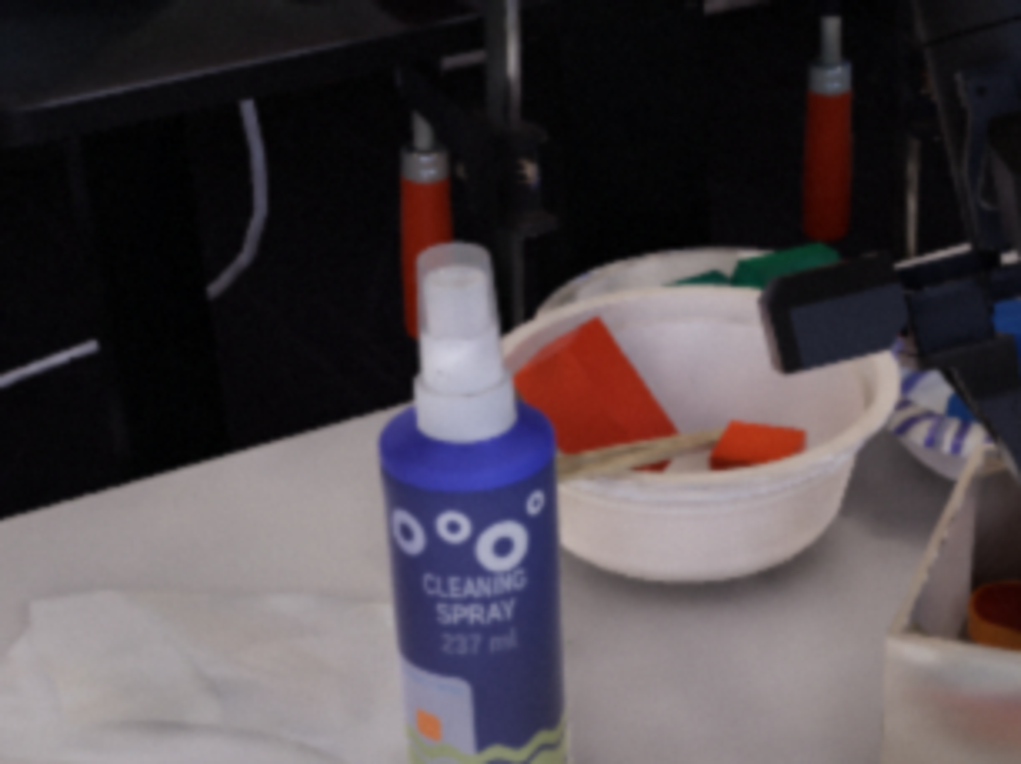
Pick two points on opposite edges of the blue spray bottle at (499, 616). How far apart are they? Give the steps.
Physical size ≈ 4.9 cm
Endpoints: (394, 622), (563, 613)
Size in the image = √((563 - 394)² + (622 - 613)²) = 169 px
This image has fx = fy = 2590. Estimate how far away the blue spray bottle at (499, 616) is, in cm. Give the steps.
Distance = focal length × physical size / size in the image = 2590 × 4.9 / 169 = 75.1 cm
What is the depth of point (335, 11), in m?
1.028
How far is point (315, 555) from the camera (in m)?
0.950
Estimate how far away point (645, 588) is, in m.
0.931
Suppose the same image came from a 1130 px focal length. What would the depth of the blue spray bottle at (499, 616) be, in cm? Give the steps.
Distance = focal length × physical size / size in the image = 1130 × 4.9 / 169 = 32.8 cm
